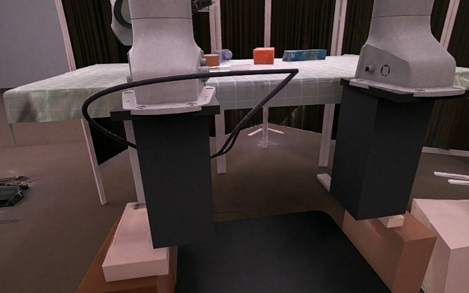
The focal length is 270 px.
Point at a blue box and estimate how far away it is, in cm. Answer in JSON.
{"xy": [295, 58], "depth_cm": 124.0}
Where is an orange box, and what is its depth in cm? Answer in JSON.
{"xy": [266, 59], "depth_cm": 113.7}
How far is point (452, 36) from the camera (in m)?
1.366
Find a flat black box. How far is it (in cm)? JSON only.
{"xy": [8, 200], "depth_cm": 145.5}
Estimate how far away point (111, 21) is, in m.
1.427
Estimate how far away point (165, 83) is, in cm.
42.9
